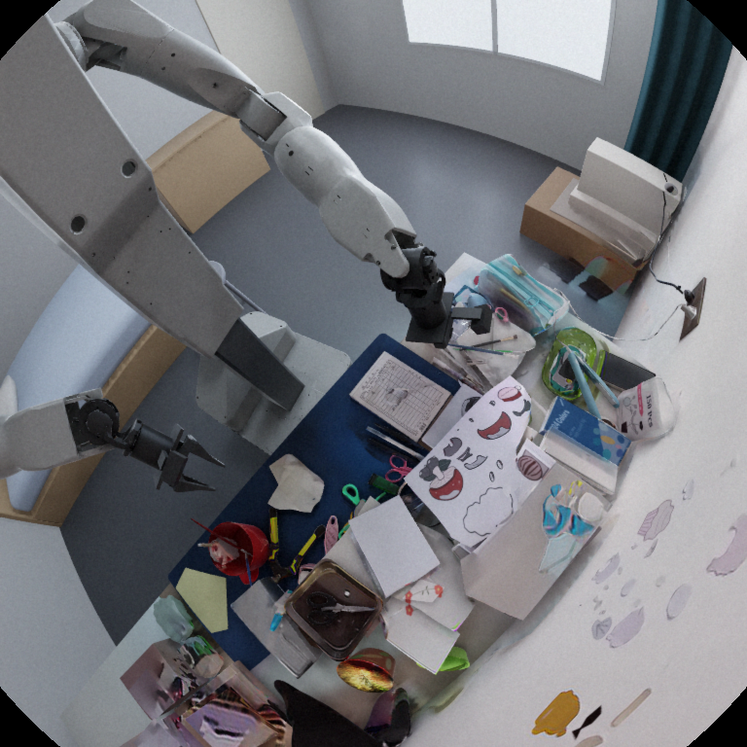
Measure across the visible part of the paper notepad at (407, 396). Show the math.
Actual size: about 12.4 cm
Edge pixels: (389, 423), (423, 375)
Size in the image = sqrt((423 - 389)^2 + (423 - 375)^2) = 59 px
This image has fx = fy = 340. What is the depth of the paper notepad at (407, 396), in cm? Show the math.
Distance = focal length * actual size / size in the image = 340 * 12.4 / 59 = 71.5 cm
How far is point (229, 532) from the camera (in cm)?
61.6
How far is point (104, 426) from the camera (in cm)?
35.6
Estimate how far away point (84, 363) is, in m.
1.368
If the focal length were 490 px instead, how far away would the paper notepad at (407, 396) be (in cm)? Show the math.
Distance = focal length * actual size / size in the image = 490 * 12.4 / 59 = 103.0 cm
